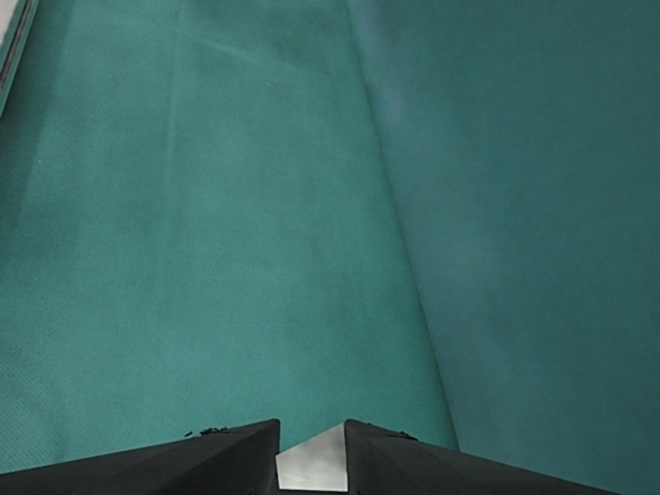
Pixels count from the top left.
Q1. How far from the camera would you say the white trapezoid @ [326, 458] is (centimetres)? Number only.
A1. 10.1

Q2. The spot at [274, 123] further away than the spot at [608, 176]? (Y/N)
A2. Y

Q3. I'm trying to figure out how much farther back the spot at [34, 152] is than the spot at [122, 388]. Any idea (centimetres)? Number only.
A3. 4.0

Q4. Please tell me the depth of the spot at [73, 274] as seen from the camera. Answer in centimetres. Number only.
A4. 22.2

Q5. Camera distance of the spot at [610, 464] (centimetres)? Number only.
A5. 21.6

